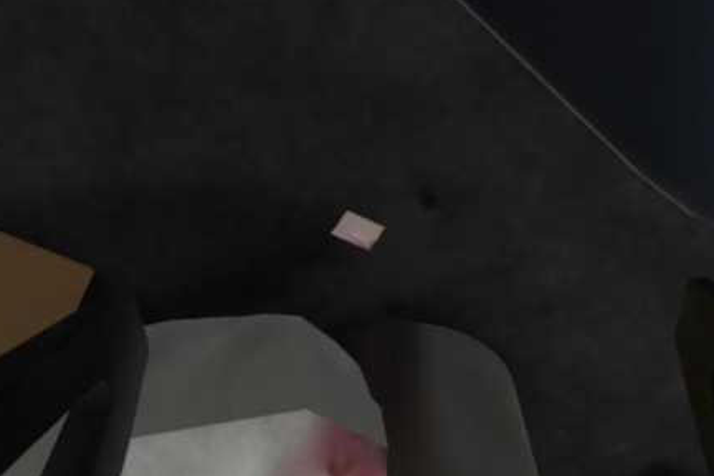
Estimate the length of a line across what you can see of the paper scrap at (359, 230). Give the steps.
Physical size ≈ 4.4 cm
Opposite edges: (339, 221), (376, 238)
Size in pixels = √((376 - 339)² + (238 - 221)²) = 41 px
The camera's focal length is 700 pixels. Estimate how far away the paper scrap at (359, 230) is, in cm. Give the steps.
Depth = focal length × physical size / size in pixels = 700 × 4.4 / 41 = 75.1 cm
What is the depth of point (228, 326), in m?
0.630
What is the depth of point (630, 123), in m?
0.222
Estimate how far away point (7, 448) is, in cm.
8.0
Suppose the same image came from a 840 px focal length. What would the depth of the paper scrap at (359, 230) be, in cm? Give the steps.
Depth = focal length × physical size / size in pixels = 840 × 4.4 / 41 = 90.1 cm
